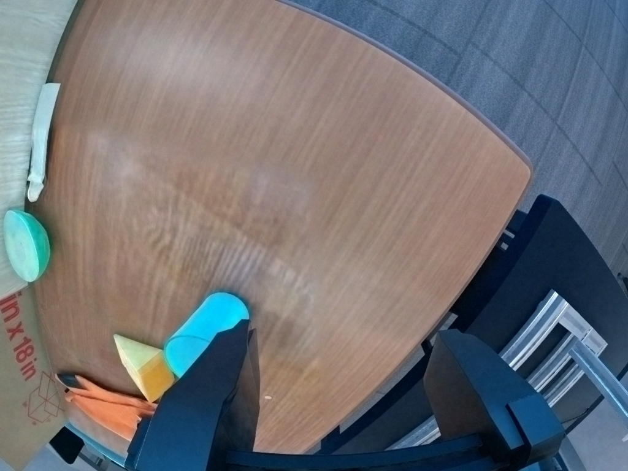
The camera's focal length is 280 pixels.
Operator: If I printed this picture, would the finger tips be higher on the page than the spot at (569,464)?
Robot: Yes.
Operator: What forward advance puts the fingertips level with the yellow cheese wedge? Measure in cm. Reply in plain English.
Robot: Looks like 6.1 centimeters.
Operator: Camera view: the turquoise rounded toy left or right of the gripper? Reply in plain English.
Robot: Left, as far as I can tell.
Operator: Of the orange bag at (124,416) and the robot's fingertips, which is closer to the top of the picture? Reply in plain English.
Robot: The robot's fingertips are nearer the top of the picture than the orange bag at (124,416).
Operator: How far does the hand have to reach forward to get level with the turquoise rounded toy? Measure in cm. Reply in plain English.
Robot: Estimated 6.1 centimeters.
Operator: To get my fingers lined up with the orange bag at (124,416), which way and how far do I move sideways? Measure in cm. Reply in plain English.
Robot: Estimate: 23.4 centimeters to the left.
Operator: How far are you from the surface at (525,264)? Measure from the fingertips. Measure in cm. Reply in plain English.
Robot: My estimate: 20.1 centimeters.
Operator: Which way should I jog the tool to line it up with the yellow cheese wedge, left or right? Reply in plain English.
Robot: The yellow cheese wedge? left.
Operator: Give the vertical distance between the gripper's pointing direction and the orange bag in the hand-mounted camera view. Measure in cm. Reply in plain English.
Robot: 22.0 centimeters down relative to the gripper axis.
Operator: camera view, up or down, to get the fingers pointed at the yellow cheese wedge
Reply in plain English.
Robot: Shift down.
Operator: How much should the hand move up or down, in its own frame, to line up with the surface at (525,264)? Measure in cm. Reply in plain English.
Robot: It's 3.0 centimeters down in the gripper's frame.
